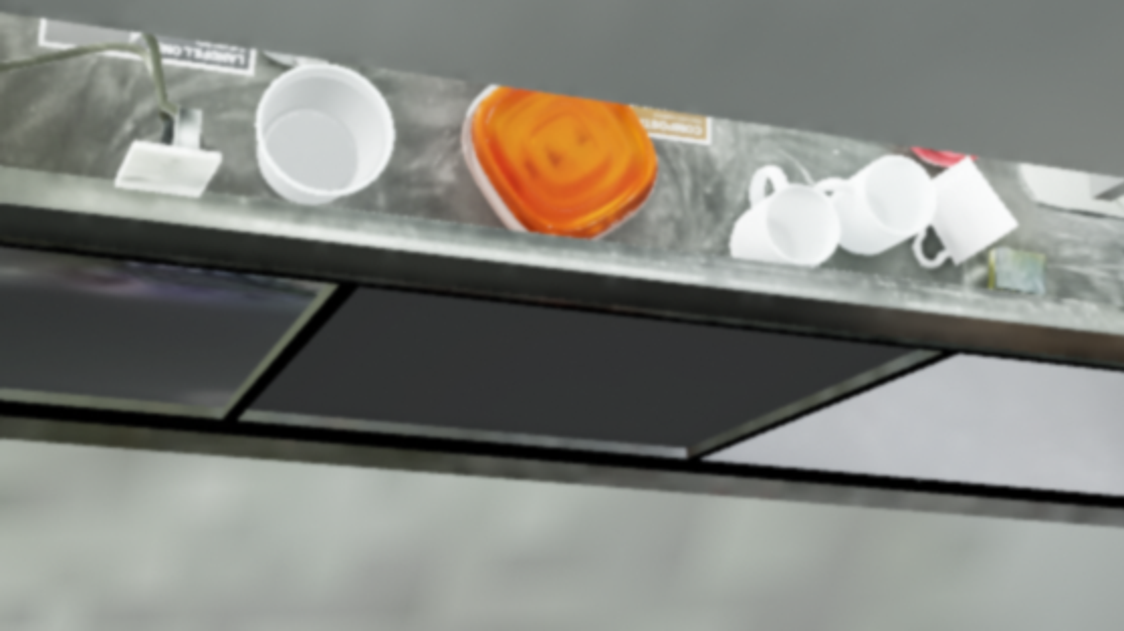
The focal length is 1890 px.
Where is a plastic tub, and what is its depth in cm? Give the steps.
Location: (325, 119)
Opposite edges: (324, 65), (324, 203)
Apparent size = 203 - 65 = 138 px
Actual size: about 11.9 cm
Depth = focal length * actual size / apparent size = 1890 * 11.9 / 138 = 163.0 cm
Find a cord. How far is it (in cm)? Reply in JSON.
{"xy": [95, 47], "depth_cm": 146.8}
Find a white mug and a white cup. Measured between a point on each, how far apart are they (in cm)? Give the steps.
White mug: at (886, 186), depth: about 183.4 cm
White cup: at (963, 234), depth: about 182.7 cm
Difference in the image plane: about 8.7 cm
Depth difference = 183.4 - 182.7 = 0.7 cm
Distance = sqrt(difference in the image plane^2 + depth difference^2) = sqrt(8.7^2 + 0.7^2) = 8.7 cm
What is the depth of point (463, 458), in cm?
254.5
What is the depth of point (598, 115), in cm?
172.1
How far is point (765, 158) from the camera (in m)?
1.833
